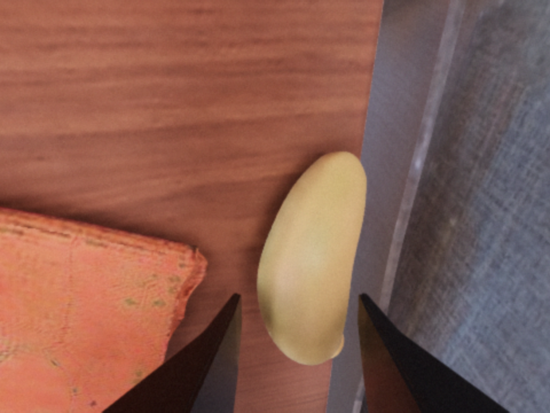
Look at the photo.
Distance of the yellow banana @ x=309, y=282 from the lens? (in cm)
Answer: Approx. 12.0 centimetres.
what depth is the spot at pixel x=33, y=376 at
(in cm)
Answer: Approx. 15.1 centimetres.
whats closer to the camera the spot at pixel x=193, y=368 or the spot at pixel x=91, y=228
Answer: The spot at pixel x=193, y=368.
Give an estimate of the distance between the spot at pixel x=169, y=259 and the yellow banana @ x=309, y=282. (in cm)
Answer: Approx. 4.7 centimetres.
At what distance from the camera does the spot at pixel x=53, y=227 appear? (in cm)
Answer: Approx. 11.6 centimetres.
In this picture, how far from the camera is the spot at pixel x=383, y=364? (in cm)
Answer: Approx. 10.4 centimetres.
Range to the spot at pixel x=169, y=259? (in cm)
Answer: Approx. 12.9 centimetres.
